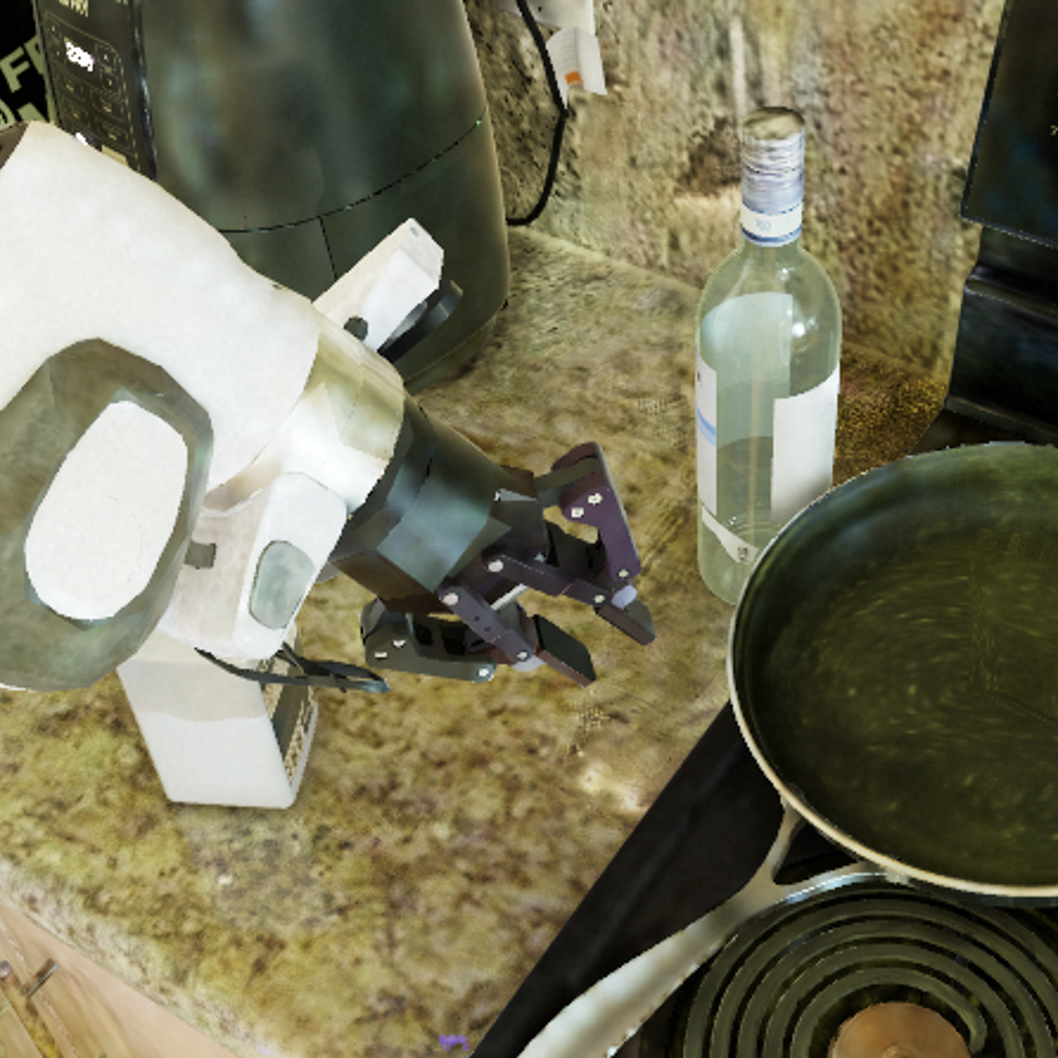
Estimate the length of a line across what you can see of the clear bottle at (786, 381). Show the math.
Actual size: about 7.5 cm
Endpoints: (695, 381), (839, 381)
Size in the image = 839 - 695 = 144 px
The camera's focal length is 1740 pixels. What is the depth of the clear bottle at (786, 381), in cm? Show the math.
Depth = focal length * actual size / size in the image = 1740 * 7.5 / 144 = 90.6 cm
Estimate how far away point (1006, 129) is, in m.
0.884
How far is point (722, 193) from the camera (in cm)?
115.0
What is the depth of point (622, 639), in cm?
100.9
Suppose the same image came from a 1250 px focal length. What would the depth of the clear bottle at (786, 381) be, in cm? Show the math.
Depth = focal length * actual size / size in the image = 1250 * 7.5 / 144 = 65.1 cm
